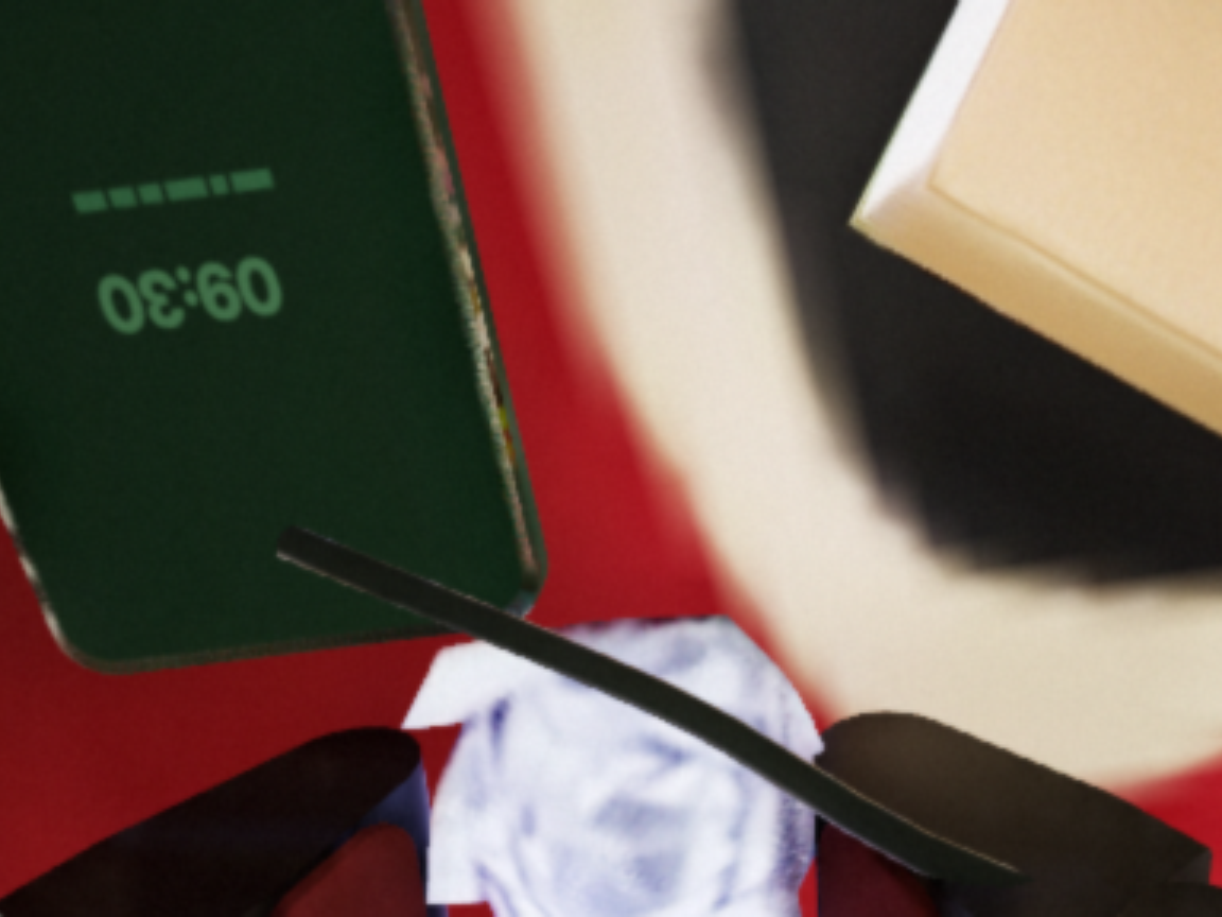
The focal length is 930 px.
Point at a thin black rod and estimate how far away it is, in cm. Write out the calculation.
Pixel: (657, 692)
Edges: (289, 527), (1014, 887)
Span in the image = sqrt((1014 - 289)^2 + (887 - 527)^2) = 809 px
Real span ≈ 11.2 cm
Depth = focal length * real span / span in the image = 930 * 11.2 / 809 = 12.9 cm
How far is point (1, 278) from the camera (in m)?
0.13
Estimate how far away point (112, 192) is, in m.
0.12
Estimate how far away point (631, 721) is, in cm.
12.9
